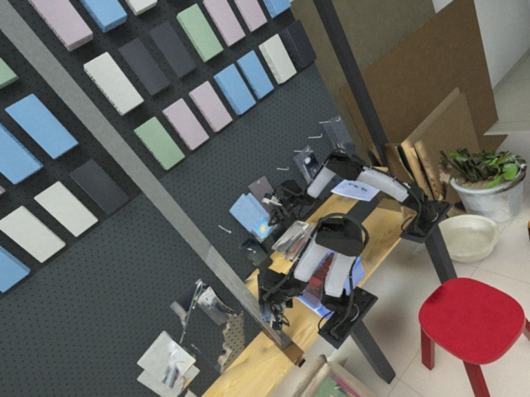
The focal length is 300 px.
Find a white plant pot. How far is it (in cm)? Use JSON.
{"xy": [476, 188], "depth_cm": 144.1}
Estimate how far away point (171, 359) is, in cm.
112.3
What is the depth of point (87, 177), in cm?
98.7
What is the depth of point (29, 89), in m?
0.93
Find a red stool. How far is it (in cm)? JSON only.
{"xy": [484, 312], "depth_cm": 94.7}
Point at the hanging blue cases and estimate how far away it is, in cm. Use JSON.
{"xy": [248, 209], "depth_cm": 131.3}
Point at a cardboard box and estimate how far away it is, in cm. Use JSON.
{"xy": [328, 367], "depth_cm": 125.9}
